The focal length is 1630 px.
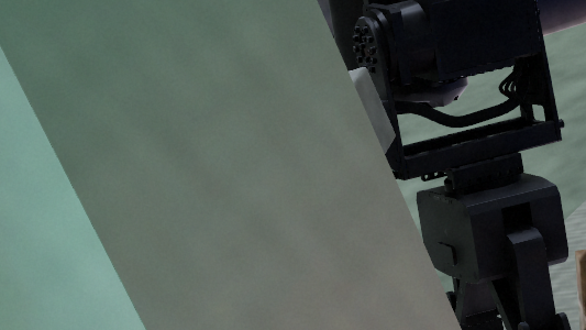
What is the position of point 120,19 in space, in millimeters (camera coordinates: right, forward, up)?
(-49, 461, 41)

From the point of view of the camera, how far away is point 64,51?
448 millimetres

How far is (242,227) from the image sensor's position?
48.7 centimetres

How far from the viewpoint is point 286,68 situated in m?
0.503

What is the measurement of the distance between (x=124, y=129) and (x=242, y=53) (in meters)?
0.050

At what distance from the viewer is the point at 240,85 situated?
490mm

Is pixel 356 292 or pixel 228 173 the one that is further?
pixel 356 292

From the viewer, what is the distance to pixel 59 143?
1.461 feet

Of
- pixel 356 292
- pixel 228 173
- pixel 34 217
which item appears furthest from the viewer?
pixel 356 292

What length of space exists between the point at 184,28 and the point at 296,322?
0.317 ft

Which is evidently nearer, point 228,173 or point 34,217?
point 34,217

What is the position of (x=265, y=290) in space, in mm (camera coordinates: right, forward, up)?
(-8, 492, -38)

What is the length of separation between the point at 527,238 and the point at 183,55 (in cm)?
44.2

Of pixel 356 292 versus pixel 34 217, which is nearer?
pixel 34 217

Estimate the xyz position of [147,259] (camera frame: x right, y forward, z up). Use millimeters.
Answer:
(-41, 463, -27)

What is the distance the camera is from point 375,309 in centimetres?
52.2

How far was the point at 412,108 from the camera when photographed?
90.5cm

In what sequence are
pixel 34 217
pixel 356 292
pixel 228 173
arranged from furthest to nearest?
pixel 356 292 → pixel 228 173 → pixel 34 217

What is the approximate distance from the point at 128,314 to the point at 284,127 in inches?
3.21

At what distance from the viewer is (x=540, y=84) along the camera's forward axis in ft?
2.999

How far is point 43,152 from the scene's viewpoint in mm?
441

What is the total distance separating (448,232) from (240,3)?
17.56 inches

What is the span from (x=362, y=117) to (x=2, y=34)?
13.4 centimetres
